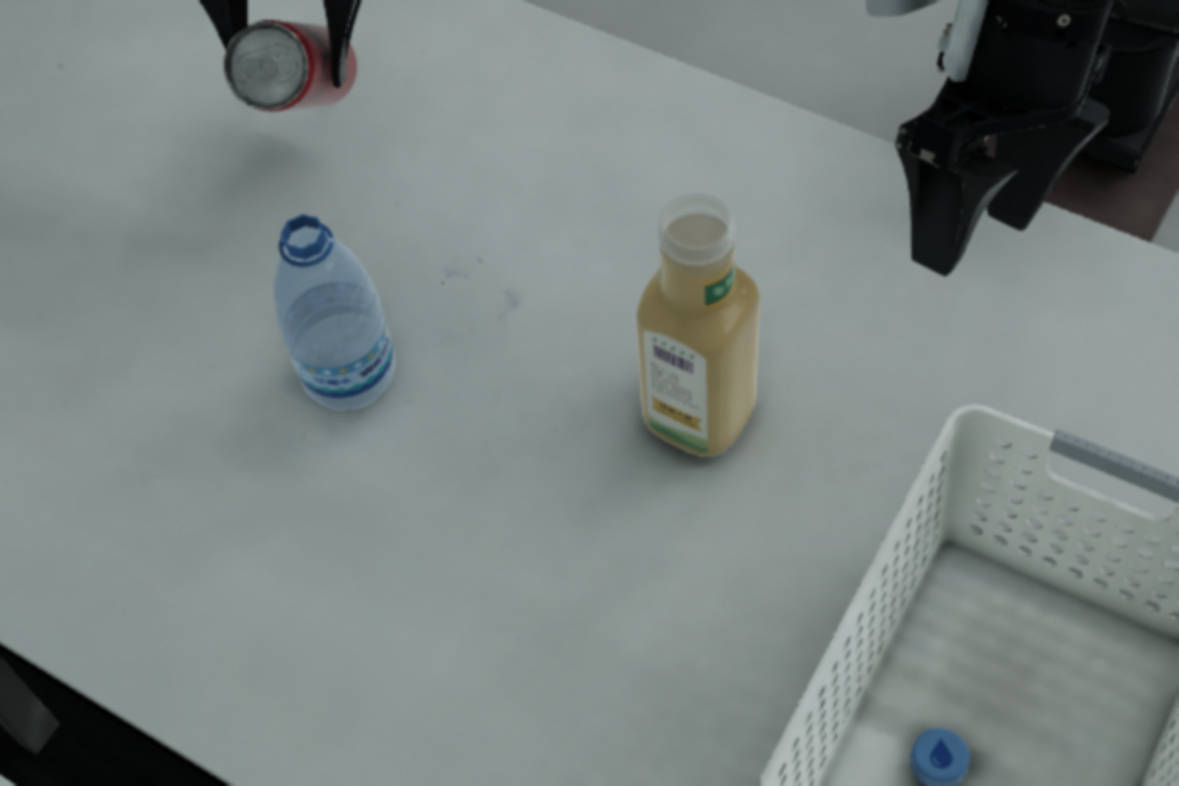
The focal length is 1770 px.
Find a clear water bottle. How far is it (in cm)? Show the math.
Pixel: (355, 342)
Edge pixels: (280, 328), (378, 295)
Span in pixels = √((378 - 280)² + (328 - 295)²) = 103 px
Real span ≈ 6.3 cm
Depth = focal length · real span / span in pixels = 1770 · 6.3 / 103 = 108.3 cm
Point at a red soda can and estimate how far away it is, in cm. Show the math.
Pixel: (268, 66)
Edge pixels: (290, 21), (290, 110)
Span in pixels = 110 - 21 = 89 px
Real span ≈ 5.5 cm
Depth = focal length · real span / span in pixels = 1770 · 5.5 / 89 = 109.4 cm
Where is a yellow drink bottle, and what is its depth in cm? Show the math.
Pixel: (719, 379)
Edge pixels: (639, 348), (758, 348)
Span in pixels = 758 - 639 = 119 px
Real span ≈ 7.3 cm
Depth = focal length · real span / span in pixels = 1770 · 7.3 / 119 = 108.6 cm
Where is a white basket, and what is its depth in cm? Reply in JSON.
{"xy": [934, 604], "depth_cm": 103.4}
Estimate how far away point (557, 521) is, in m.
1.092
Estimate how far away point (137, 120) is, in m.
1.302
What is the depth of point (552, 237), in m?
1.204
